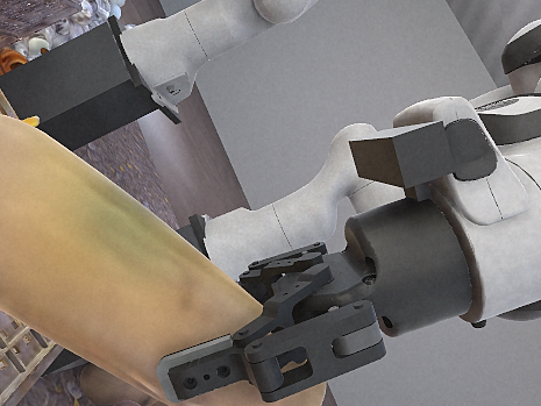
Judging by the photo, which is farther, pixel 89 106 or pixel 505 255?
pixel 89 106

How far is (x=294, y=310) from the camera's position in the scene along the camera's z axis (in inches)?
8.65

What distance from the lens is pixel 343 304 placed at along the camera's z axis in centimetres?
20.5

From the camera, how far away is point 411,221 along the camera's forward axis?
221 mm

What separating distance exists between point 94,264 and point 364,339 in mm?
131

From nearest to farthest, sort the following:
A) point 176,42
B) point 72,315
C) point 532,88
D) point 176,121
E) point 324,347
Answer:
point 324,347
point 72,315
point 532,88
point 176,42
point 176,121

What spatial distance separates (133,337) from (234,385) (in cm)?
5.7

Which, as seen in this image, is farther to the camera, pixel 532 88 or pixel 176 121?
pixel 176 121

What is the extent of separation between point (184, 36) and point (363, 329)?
0.831 metres

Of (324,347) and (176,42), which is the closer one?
(324,347)

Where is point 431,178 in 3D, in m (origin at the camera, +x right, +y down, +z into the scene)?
(0.076, -0.011, 0.196)

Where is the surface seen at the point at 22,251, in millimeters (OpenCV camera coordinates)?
(-114, 23, 200)

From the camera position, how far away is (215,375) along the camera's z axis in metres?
0.193

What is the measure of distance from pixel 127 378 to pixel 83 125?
83.5cm

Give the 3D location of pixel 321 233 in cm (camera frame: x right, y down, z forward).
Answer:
(9.5, 5.6, 77.1)

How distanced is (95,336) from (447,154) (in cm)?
18.7

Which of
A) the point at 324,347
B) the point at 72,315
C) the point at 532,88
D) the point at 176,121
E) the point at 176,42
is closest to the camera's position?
the point at 324,347

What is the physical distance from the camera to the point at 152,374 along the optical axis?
205 millimetres

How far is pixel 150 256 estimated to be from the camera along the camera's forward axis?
0.720ft

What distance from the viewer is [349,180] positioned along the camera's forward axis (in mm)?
767

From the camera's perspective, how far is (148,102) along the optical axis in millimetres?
959

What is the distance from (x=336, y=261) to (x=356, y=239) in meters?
0.035

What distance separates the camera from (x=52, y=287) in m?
0.199
